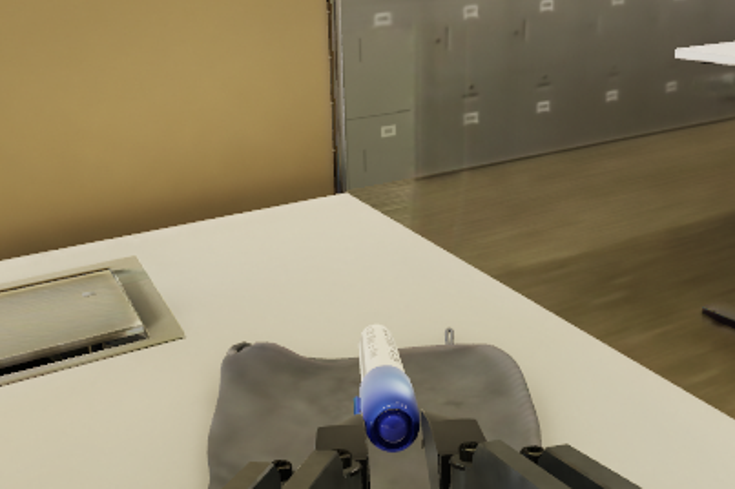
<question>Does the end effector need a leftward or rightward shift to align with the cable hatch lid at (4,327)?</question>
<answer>left</answer>
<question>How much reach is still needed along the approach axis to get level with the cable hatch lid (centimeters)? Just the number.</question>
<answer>21.8</answer>
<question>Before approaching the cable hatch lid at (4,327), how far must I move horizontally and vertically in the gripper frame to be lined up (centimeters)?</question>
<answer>left 21.4, then down 1.4</answer>
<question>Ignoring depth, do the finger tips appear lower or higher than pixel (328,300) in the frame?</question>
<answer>lower</answer>
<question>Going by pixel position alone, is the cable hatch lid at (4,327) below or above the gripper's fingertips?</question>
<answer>above</answer>
